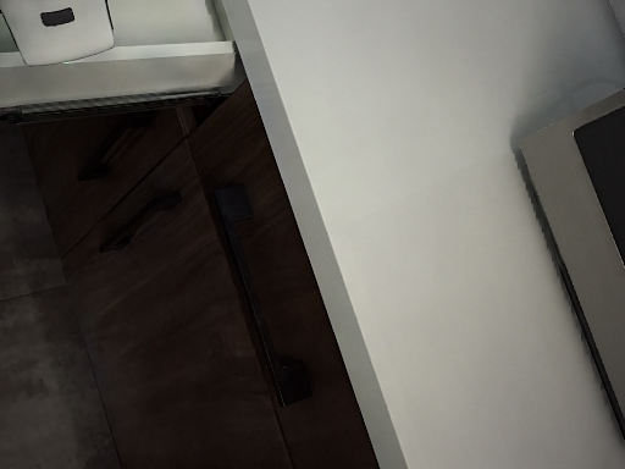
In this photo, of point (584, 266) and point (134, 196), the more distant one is point (134, 196).
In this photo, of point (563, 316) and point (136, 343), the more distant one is point (136, 343).
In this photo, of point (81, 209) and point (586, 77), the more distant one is point (81, 209).
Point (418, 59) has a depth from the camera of 0.728 meters.
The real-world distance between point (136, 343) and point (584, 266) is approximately 0.631 meters.
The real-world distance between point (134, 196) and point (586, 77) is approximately 0.595 meters.
